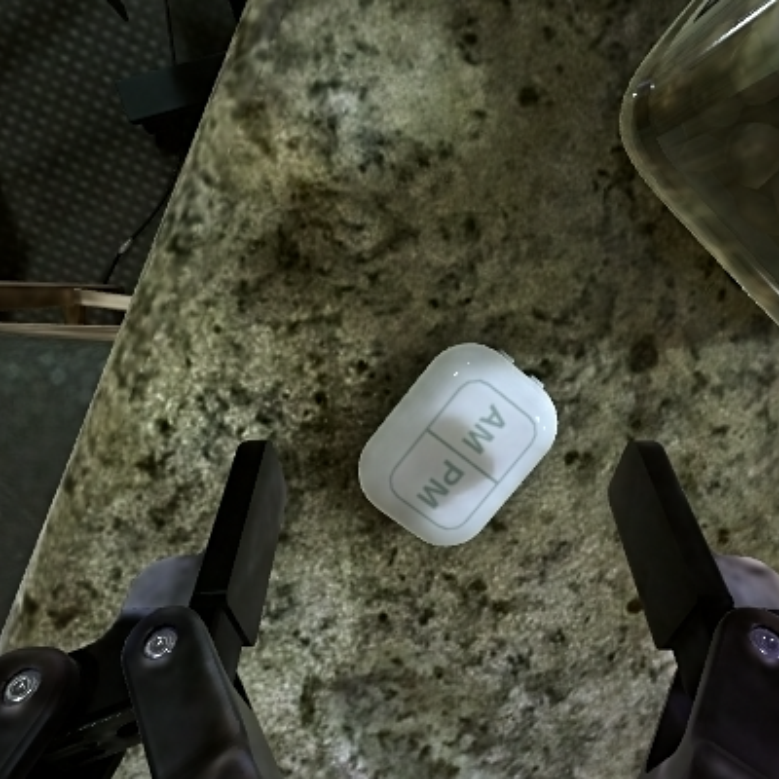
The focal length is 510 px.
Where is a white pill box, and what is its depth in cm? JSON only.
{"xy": [441, 483], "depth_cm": 14.7}
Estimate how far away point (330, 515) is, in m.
0.170
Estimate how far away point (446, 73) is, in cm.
14.8
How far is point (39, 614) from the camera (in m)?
0.168
